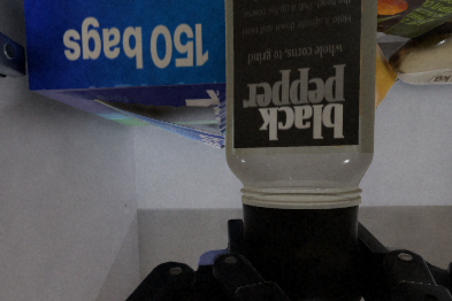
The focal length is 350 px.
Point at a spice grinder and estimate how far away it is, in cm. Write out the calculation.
Position in the image: (285, 89)
Edges: (225, 73), (375, 73)
Apparent size = 375 - 225 = 150 px
Actual size ≈ 5.0 cm
Distance from the camera = focal length * actual size / apparent size = 350 * 5.0 / 150 = 11.7 cm
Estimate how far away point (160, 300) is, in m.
0.098
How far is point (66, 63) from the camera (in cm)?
19.5
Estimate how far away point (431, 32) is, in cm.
28.9
